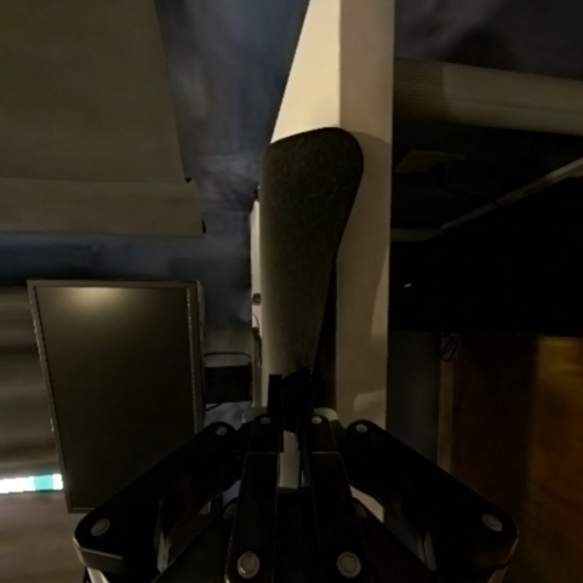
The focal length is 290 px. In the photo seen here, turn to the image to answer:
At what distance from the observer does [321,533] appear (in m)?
0.075

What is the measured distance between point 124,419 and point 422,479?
0.713m

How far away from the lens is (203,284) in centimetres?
91.2

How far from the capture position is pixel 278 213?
197 mm

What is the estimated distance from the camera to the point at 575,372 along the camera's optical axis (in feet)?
2.326

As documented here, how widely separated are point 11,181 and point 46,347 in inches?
12.97

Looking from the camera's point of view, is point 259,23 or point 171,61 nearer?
point 259,23

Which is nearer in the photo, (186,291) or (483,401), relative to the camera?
(186,291)

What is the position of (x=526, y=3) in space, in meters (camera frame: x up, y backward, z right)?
(0.316, -0.367, 0.260)

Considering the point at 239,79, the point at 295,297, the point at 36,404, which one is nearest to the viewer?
the point at 295,297

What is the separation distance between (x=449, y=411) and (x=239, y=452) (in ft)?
3.934

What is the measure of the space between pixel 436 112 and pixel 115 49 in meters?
0.325

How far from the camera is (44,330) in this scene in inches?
23.30

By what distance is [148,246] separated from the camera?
881 millimetres

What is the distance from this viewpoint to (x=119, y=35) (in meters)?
0.311

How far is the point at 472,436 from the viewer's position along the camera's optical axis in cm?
98.7

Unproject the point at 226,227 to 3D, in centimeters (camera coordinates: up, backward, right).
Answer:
(19.0, -92.9, -20.6)

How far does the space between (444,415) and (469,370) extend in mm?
201

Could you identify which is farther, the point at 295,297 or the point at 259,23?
the point at 259,23

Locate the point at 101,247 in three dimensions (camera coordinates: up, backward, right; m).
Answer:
(0.119, -0.854, -0.556)

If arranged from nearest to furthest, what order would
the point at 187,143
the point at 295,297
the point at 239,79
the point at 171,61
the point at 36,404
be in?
1. the point at 295,297
2. the point at 171,61
3. the point at 239,79
4. the point at 187,143
5. the point at 36,404

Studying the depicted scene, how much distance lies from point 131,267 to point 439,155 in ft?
2.762

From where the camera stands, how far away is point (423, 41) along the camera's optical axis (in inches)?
15.97
